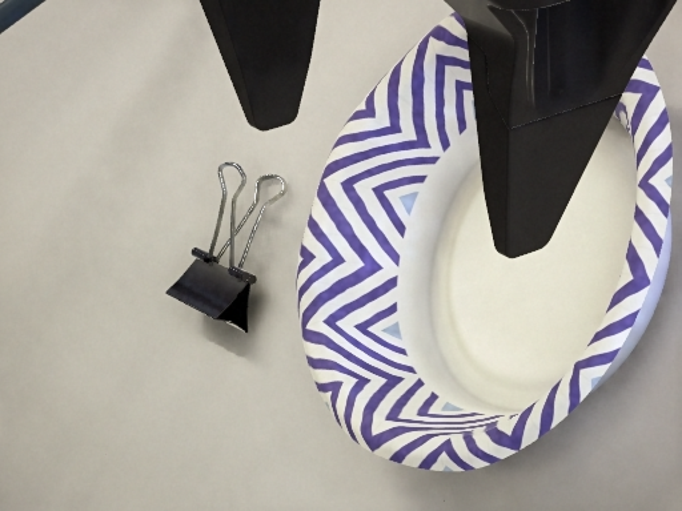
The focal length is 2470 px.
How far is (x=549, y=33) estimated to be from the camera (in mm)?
462

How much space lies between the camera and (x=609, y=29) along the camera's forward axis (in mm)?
466

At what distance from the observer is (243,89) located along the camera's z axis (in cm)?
55.2

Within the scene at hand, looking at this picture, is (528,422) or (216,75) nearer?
(528,422)

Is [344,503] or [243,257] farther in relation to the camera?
[243,257]

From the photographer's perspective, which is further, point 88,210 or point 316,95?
point 88,210

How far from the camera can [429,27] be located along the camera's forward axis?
84.0cm

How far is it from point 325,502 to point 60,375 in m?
0.165

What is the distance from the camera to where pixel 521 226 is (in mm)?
484

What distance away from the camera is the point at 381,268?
79.7 centimetres

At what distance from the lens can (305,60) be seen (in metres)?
0.557

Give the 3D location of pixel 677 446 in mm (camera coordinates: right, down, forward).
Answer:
(97, 55, 713)

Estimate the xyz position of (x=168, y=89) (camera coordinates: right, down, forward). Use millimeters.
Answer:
(-66, -63, 938)

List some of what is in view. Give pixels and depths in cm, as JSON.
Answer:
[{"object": "binder clip", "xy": [223, 285], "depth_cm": 86.6}]

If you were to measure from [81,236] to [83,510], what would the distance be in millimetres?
112

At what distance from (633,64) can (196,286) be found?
1.365 ft

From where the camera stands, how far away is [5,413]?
37.73 inches

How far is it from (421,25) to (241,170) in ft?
0.263
